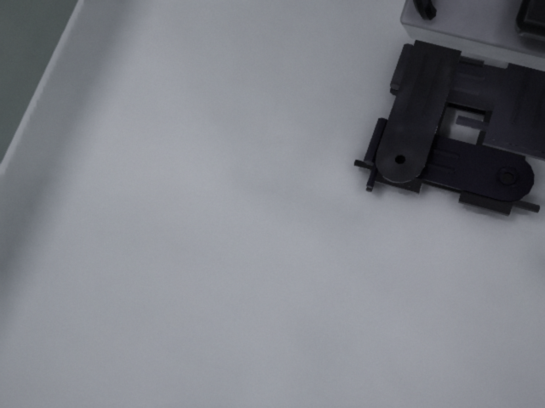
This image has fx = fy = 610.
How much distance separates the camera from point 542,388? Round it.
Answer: approx. 13 inches
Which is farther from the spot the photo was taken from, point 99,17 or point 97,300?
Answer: point 99,17
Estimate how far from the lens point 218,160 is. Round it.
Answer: approx. 17 inches
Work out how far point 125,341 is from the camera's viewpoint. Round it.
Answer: approx. 16 inches
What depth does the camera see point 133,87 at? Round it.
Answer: approx. 18 inches
